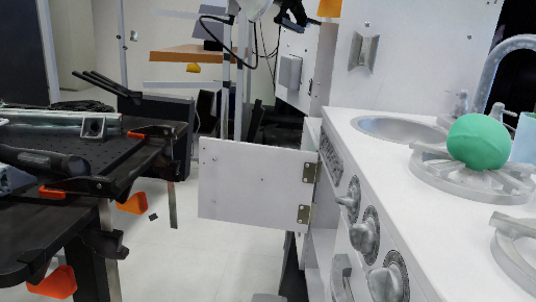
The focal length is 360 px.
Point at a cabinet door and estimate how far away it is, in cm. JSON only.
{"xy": [283, 179], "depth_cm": 72.7}
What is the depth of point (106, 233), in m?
0.540
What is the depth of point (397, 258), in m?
0.294
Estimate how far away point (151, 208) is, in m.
1.928
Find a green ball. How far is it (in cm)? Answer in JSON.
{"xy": [481, 148], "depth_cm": 36.2}
